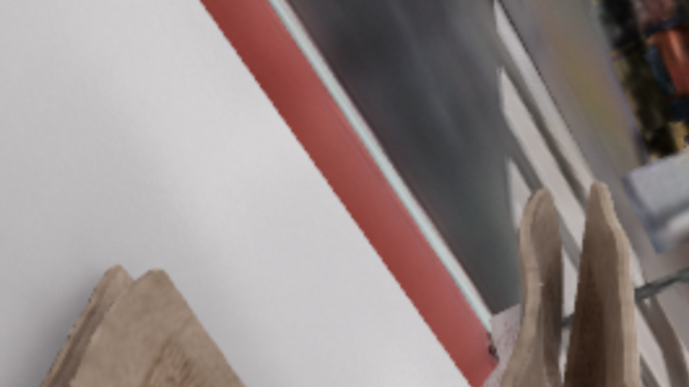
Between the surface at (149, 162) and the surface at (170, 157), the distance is 14 mm.
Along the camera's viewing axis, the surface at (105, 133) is 331 mm out.
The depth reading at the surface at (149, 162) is 346 mm.
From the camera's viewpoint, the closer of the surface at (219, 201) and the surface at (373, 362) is the surface at (219, 201).
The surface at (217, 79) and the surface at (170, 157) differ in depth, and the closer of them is the surface at (170, 157).
